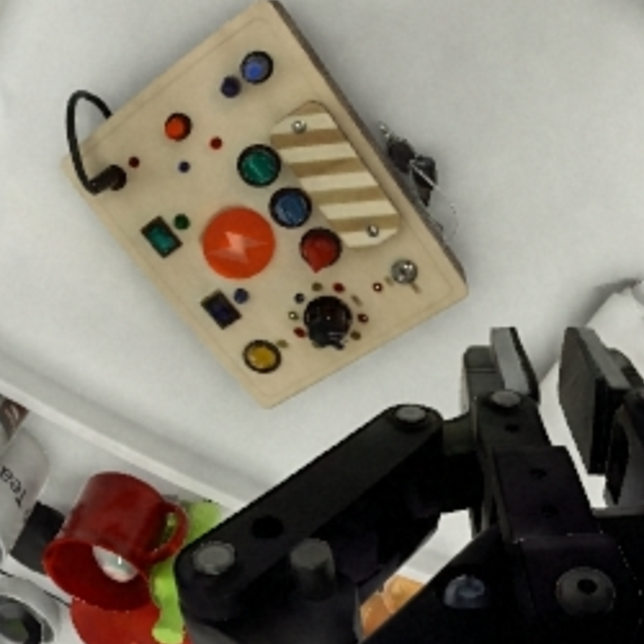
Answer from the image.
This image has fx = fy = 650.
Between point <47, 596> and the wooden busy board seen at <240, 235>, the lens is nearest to the wooden busy board seen at <240, 235>.
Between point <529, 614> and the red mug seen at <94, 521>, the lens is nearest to point <529, 614>.
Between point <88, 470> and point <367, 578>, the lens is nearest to point <367, 578>.
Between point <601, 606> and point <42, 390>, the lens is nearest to point <601, 606>.
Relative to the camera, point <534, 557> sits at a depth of 7.0 centimetres.
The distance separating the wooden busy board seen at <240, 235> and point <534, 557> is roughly 30.1 centimetres.
